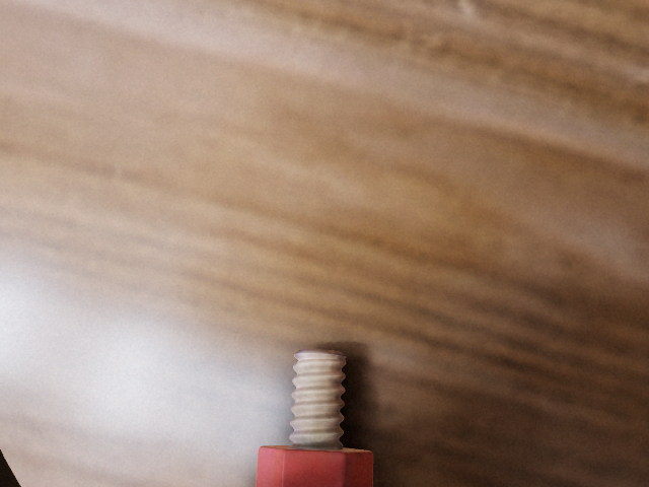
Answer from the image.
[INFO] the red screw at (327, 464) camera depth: 14 centimetres
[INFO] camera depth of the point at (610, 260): 16 centimetres
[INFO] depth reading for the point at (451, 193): 16 centimetres
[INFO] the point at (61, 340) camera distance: 17 centimetres
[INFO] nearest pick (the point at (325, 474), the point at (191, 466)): the point at (325, 474)
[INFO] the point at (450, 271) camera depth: 16 centimetres
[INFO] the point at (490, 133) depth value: 16 centimetres
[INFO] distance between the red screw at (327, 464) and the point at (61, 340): 7 centimetres
